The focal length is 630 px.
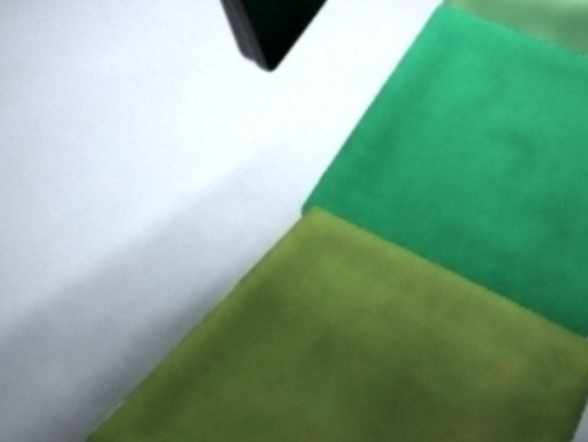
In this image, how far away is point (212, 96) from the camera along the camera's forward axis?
0.741 feet

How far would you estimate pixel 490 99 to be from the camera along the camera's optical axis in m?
0.119

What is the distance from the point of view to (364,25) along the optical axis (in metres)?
0.263

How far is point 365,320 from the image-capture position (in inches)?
3.72

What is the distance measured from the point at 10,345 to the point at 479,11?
0.150m

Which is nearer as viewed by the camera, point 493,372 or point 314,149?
point 493,372

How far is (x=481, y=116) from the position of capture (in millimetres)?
117

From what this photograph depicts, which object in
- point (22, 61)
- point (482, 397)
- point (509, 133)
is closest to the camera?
point (482, 397)

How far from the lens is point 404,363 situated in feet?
0.292

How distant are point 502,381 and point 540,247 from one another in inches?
1.08

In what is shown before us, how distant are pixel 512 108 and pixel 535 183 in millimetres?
16

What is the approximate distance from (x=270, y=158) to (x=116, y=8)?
107 millimetres

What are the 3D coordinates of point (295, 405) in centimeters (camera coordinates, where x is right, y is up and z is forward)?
(0.0, -2.5, 8.5)

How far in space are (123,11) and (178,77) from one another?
50 millimetres

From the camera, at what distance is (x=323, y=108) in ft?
0.732

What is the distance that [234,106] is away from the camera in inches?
8.74

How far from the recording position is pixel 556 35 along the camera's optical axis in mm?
170

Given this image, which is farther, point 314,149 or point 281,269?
point 314,149

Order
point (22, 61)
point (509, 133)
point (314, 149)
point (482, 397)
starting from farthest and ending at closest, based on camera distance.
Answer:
1. point (22, 61)
2. point (314, 149)
3. point (509, 133)
4. point (482, 397)

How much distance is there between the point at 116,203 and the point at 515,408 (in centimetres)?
13.6

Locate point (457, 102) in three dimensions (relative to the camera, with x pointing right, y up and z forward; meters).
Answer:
(0.031, 0.022, 0.120)

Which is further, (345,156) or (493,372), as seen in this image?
(345,156)

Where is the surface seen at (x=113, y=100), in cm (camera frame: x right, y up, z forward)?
(-6.0, 4.0, 22.2)
